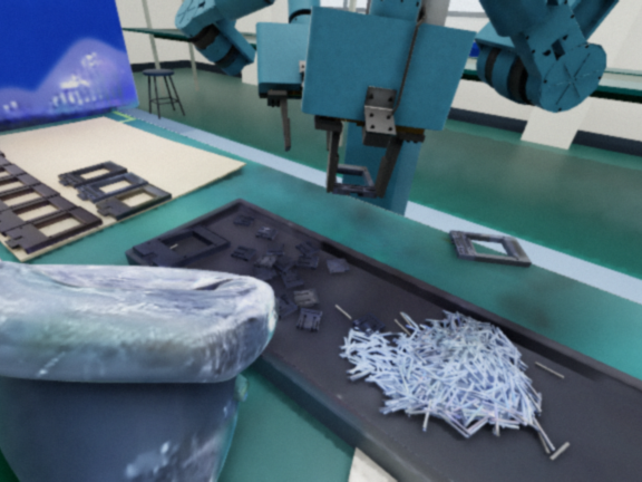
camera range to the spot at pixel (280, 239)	37 centimeters.
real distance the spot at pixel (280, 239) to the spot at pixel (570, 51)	38 centimeters.
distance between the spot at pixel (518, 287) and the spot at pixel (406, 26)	28 centimeters.
